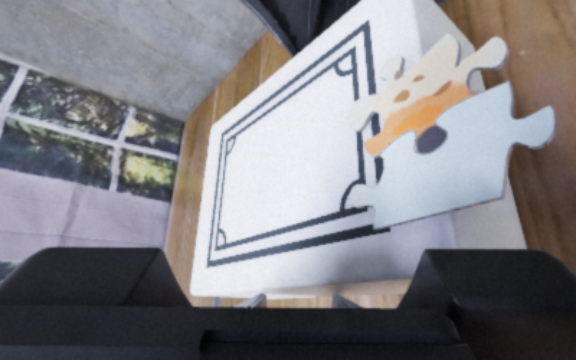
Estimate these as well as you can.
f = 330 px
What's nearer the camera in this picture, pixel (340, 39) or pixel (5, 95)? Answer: pixel (340, 39)
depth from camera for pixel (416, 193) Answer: 9.2 cm
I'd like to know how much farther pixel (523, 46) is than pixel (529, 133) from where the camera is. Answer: 15.8 cm
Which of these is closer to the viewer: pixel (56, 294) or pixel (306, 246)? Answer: pixel (56, 294)
